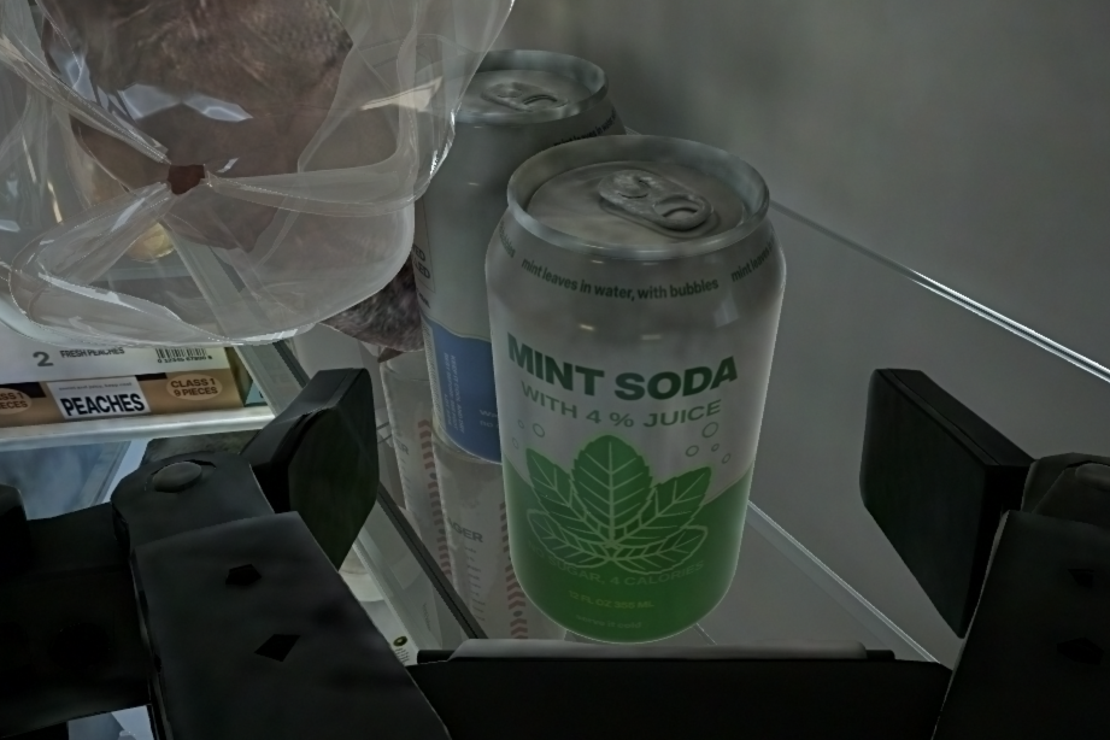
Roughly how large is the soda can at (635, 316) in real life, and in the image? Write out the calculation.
Physical size ≈ 12.6 cm
Edge pixels: (635, 135), (635, 643)
Size in pixels = 643 − 135 = 508 px
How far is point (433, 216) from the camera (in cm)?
21.9
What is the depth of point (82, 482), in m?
0.929
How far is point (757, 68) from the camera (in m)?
0.206
